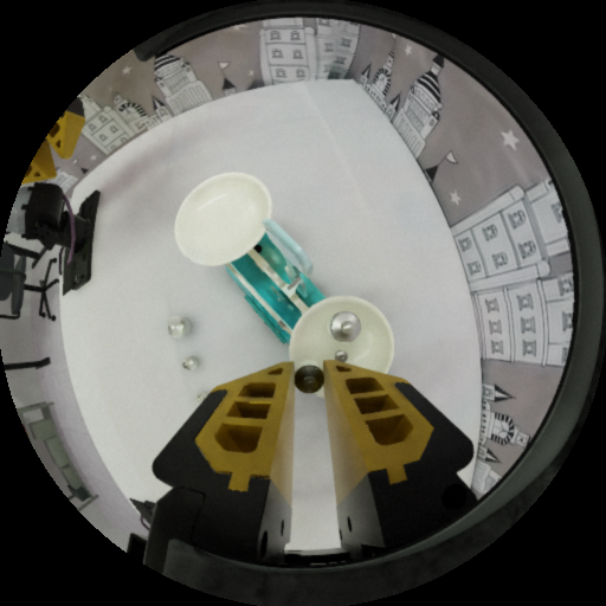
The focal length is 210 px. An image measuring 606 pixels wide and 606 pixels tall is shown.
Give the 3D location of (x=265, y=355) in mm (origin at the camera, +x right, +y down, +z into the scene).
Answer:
(-39, 55, 215)

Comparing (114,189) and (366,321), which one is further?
(114,189)

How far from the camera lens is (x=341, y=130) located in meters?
0.241

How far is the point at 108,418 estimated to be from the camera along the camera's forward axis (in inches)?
8.13

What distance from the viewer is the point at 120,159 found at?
249 millimetres

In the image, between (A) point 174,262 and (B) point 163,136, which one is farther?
(B) point 163,136

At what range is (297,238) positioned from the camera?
0.739ft

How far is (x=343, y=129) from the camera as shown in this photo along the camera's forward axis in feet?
0.790

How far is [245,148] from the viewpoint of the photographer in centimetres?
23.9

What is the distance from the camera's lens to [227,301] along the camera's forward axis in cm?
22.0

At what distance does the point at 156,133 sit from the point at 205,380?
0.469 m

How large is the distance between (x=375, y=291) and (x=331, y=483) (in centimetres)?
24.8

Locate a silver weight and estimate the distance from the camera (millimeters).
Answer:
(175, 323), 195 millimeters

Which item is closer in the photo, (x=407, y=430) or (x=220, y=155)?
(x=407, y=430)

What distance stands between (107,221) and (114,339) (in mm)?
206

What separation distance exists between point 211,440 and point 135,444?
1.153 ft

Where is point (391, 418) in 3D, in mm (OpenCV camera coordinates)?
(23, 30, 45)

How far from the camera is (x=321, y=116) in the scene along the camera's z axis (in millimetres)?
244
